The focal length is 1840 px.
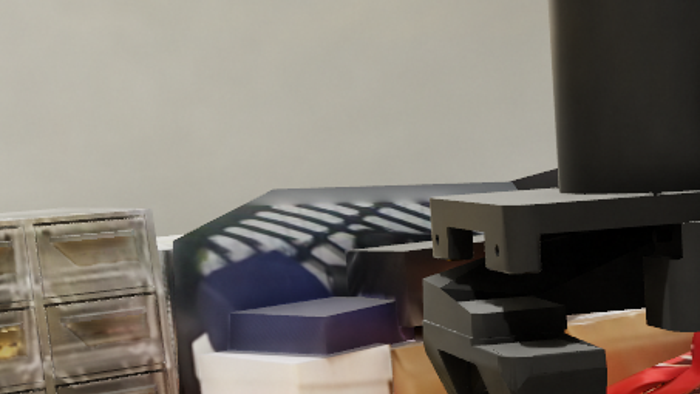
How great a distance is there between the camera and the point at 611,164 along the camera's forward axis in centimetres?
37.2

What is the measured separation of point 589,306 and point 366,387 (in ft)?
1.31

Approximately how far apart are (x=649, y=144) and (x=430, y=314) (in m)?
0.07

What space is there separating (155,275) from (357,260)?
0.09 metres

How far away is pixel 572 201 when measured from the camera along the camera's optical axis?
353mm

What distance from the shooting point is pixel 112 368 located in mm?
807

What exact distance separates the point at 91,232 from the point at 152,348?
0.06m

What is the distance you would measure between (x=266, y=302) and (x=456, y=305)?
46.3 centimetres

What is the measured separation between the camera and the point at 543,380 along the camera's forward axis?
35.1cm

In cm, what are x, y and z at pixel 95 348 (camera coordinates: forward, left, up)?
(80.4, 11.1, -6.6)

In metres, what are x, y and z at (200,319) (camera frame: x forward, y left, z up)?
(0.831, 0.068, -0.055)

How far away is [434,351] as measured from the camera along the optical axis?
15.85 inches

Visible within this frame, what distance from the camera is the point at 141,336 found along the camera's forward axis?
81.7 centimetres

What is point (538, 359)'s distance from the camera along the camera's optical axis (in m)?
0.35

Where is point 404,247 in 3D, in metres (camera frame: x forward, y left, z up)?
(0.838, -0.025, -0.023)

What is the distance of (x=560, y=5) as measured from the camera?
382mm

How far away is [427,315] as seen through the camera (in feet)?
1.34
